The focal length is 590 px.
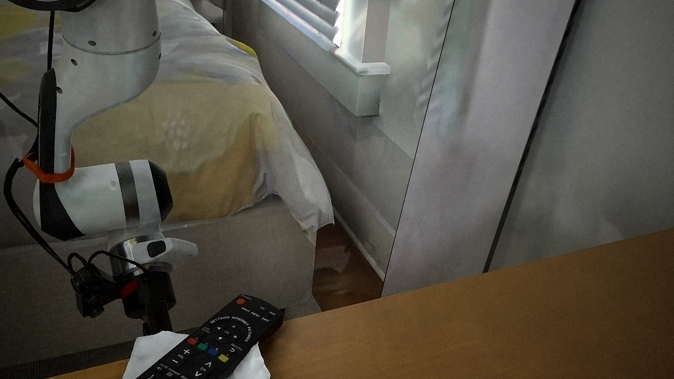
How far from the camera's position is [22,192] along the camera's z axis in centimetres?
112.3

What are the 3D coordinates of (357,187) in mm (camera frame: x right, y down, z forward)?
(71, -6, 2028)

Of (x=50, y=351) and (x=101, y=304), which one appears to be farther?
(x=50, y=351)

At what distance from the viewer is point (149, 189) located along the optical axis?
0.835 metres

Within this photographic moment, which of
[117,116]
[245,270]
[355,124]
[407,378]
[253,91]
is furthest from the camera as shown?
[355,124]

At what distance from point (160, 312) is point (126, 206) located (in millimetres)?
155

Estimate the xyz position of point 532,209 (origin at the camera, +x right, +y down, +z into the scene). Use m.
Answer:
(0.401, 0.041, 1.212)

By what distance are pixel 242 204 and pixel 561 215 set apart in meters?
0.661

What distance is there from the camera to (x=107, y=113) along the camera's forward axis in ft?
3.859

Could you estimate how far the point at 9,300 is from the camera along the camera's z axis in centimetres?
118.4

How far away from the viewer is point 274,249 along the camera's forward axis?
1.392 metres

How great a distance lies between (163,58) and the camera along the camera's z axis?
4.638 feet

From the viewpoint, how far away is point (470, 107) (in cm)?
124.5

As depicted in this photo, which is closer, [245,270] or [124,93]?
[124,93]

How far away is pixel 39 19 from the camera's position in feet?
5.283

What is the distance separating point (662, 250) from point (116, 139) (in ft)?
3.173

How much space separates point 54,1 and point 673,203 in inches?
34.68
